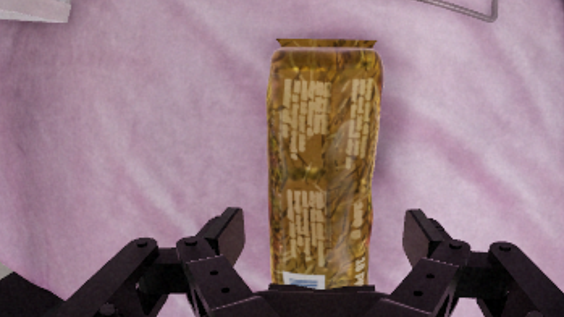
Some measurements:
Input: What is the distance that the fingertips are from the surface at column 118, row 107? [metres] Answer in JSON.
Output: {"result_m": 0.161}
